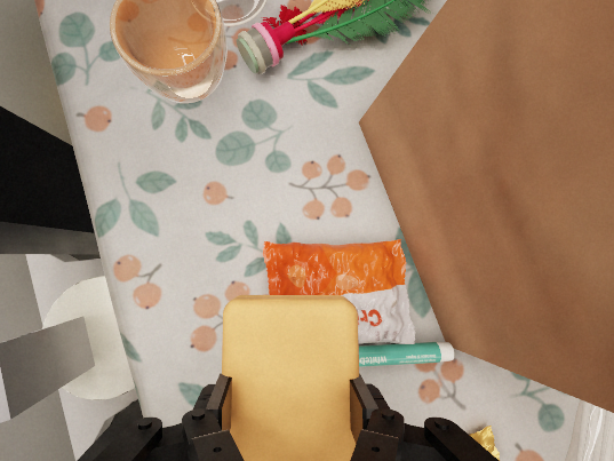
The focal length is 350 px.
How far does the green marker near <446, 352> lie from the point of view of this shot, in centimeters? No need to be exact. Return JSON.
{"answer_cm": 30}

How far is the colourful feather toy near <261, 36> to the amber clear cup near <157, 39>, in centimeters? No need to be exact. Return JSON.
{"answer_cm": 9}

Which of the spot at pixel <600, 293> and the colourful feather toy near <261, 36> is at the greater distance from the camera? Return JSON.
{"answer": "colourful feather toy near <261, 36>"}

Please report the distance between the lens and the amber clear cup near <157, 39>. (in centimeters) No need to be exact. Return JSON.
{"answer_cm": 28}

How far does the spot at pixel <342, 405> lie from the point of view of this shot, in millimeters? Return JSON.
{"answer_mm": 175}

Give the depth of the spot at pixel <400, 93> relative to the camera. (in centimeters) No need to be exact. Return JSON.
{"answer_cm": 25}

